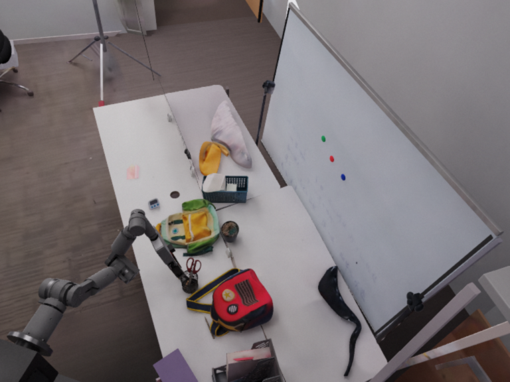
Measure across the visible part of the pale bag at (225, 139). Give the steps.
True span ≈ 20.5 cm
Edge pixels: (215, 145), (242, 132)
Span in pixels = sqrt((242 - 215)^2 + (145 - 132)^2) = 30 px
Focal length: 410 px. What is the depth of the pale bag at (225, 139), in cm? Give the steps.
Depth = focal length * true span / span in pixels = 410 * 20.5 / 30 = 280.2 cm
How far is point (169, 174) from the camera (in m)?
2.70
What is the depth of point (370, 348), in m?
2.06
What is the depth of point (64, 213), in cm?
331.6
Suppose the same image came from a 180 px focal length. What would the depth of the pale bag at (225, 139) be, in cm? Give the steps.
Depth = focal length * true span / span in pixels = 180 * 20.5 / 30 = 123.0 cm
